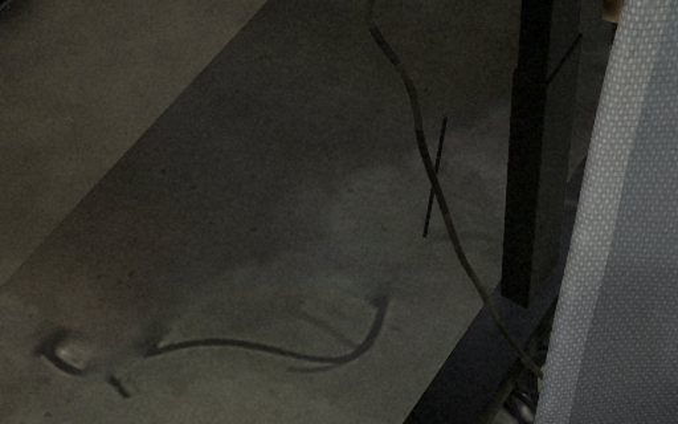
### Next, the distance between the point at (217, 314) and the point at (167, 237). In cm, please. Answer in JSON.
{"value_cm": 15}

### Kindly provide the distance between the point at (536, 394) and the point at (416, 297). In cm, please. Answer in JSON.
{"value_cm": 21}

### The point at (416, 297) is how far from the camera (cm)? Answer in JSON.
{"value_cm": 171}

### How far from the camera would you say the point at (115, 225) is (cm)? Answer in JSON.
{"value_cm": 181}

